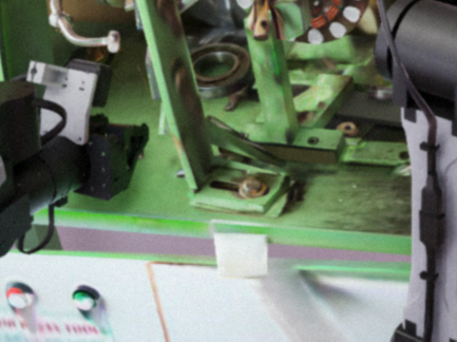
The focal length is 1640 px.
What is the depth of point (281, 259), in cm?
163.2
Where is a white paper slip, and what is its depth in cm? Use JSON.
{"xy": [240, 265], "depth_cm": 157.5}
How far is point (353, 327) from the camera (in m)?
1.65
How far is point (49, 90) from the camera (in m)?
1.57
